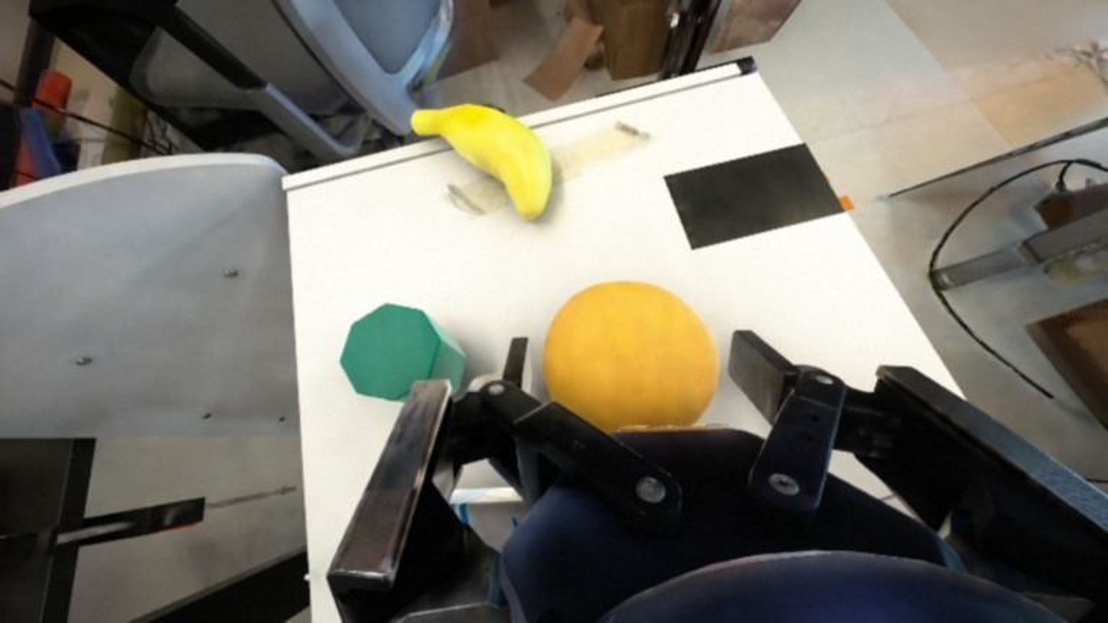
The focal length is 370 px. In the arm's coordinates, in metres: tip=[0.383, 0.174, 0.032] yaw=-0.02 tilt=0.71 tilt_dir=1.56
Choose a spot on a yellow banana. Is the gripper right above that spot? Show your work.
Yellow banana: pixel (471, 129)
Spot straight below the gripper: (620, 342)
Gap right in the image ≈ -0.072 m
Gap up in the image ≈ 0.109 m
Image right, in the arm's axes = (cos(yaw), sin(yaw)) = (cos(-0.02), sin(-0.02)) = (1.000, -0.020)
Image up, in the arm's axes = (-sin(yaw), cos(yaw)) = (0.020, 1.000)
Move = gap right × image right + gap up × image up = -0.072 × (1.000, -0.020) + 0.109 × (0.020, 1.000) = (-0.070, 0.110) m
Target = tip + move = (0.383, 0.174) + (-0.070, 0.110) = (0.313, 0.284) m
Length of the move = √((-0.070)² + 0.110²) = 0.130 m
Lined up (within 0.02 m)? 0.130 ≥ 0.02, so no
